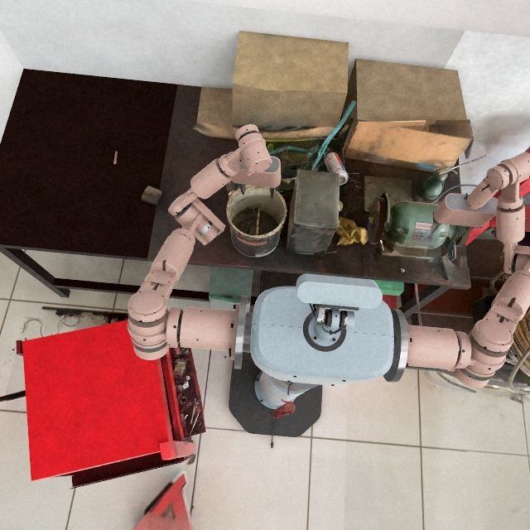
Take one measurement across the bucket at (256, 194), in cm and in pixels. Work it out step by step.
True size: about 18.1 cm
Edge pixels: (227, 221), (284, 221)
Apparent size = 284 - 227 = 57 px
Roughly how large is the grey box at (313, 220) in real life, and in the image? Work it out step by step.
True size: about 29.4 cm
Edge pixels: (310, 254), (318, 171)
Apparent size = sqrt((318 - 310)^2 + (254 - 171)^2) = 83 px
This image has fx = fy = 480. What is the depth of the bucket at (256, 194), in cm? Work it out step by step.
Depth = focal length * true size / apparent size = 480 * 18.1 / 57 = 152.4 cm
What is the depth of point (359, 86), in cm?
166.0
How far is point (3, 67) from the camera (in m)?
1.91
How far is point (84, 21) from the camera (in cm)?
165.0
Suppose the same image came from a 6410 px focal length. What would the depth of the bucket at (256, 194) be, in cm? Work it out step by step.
Depth = focal length * true size / apparent size = 6410 * 18.1 / 57 = 2035.5 cm
